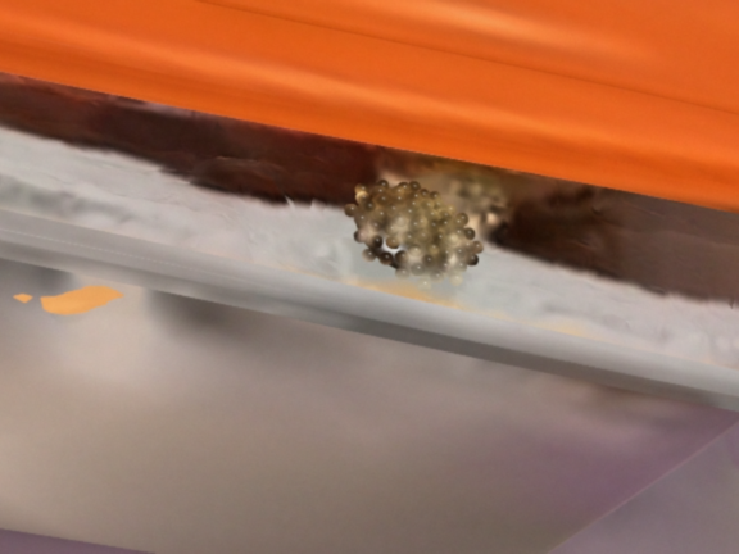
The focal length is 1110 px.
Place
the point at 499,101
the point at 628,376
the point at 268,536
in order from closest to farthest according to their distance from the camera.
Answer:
the point at 628,376 < the point at 499,101 < the point at 268,536

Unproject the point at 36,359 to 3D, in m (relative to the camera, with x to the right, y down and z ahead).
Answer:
(-0.139, 0.034, 0.467)

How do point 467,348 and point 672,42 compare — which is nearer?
point 467,348

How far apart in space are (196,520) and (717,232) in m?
0.319

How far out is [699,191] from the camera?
1.524 feet

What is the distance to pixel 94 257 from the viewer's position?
378 millimetres

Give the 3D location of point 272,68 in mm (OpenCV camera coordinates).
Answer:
(-37, -79, 424)

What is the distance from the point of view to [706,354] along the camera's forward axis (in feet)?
1.577

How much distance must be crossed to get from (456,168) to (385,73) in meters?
0.080

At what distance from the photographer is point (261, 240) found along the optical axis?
0.442 m

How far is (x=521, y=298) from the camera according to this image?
466mm

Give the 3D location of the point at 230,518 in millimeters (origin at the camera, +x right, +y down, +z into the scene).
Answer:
(-76, 133, 614)

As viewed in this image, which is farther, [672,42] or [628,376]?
[672,42]

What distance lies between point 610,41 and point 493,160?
0.087m

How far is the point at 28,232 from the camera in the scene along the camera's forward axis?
0.375 metres

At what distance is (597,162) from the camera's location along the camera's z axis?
1.478ft

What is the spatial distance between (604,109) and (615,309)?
3.32 inches

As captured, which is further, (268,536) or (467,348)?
(268,536)

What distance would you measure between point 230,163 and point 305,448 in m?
0.144

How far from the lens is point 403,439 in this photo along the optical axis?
502 mm

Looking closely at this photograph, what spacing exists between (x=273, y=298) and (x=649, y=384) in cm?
14.5

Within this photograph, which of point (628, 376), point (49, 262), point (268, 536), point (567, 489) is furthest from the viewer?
point (268, 536)

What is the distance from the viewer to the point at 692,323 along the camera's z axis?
1.570ft
